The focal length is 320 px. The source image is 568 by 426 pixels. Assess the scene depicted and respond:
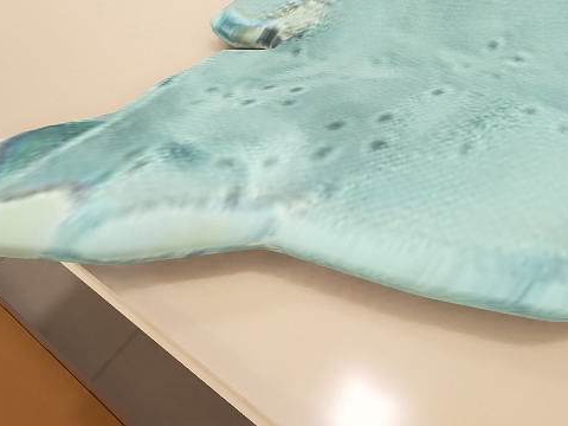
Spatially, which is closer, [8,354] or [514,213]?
[514,213]

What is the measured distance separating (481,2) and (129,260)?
0.166 meters

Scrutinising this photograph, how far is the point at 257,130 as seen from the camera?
0.288 ft

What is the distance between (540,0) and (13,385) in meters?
0.419

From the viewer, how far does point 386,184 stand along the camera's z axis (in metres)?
0.077

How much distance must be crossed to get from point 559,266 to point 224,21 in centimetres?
15.1

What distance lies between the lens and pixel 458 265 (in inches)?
2.56

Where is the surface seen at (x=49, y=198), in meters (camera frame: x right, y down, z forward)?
(-0.051, -0.003, 0.067)

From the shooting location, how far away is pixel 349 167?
80mm

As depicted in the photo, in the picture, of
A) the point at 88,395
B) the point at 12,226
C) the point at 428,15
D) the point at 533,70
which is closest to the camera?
the point at 12,226

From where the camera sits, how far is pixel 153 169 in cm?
7.2

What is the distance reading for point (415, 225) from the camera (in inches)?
2.75

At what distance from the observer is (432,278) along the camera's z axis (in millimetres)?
65

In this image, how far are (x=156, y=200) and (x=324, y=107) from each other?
2.33 inches

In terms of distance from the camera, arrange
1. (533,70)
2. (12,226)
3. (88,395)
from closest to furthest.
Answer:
1. (12,226)
2. (533,70)
3. (88,395)

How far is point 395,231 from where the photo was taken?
0.069m

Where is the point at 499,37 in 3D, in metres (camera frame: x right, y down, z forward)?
(0.081, -0.066, 0.125)

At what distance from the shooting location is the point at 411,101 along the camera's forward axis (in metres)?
0.100

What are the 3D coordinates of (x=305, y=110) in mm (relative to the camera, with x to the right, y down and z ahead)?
(6, -31, 97)

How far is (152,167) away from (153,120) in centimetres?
2.4

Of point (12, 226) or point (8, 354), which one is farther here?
point (8, 354)

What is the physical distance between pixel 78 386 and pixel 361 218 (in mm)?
302

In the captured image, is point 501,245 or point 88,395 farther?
point 88,395
